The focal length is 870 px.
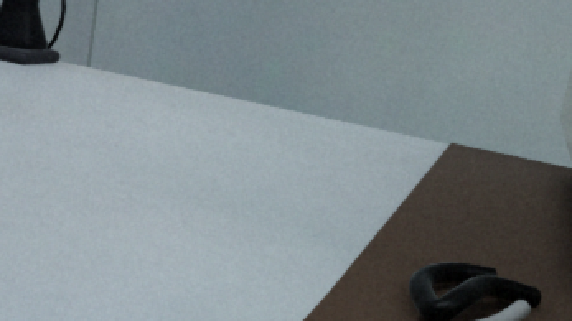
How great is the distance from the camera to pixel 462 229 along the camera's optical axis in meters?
0.476

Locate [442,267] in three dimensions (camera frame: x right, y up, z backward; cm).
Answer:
(6.6, -4.5, -36.9)

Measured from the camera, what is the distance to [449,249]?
432mm

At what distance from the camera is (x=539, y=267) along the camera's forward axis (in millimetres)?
427

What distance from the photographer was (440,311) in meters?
0.316

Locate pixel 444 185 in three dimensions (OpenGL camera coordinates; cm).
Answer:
(10.7, -1.7, -58.7)

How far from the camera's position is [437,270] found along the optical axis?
364mm

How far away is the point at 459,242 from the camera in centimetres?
44.7

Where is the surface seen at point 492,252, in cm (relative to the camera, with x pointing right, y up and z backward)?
(10.4, -4.7, -43.9)

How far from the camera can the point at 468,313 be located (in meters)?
0.344

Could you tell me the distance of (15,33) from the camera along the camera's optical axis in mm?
832

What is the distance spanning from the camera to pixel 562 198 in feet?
2.009
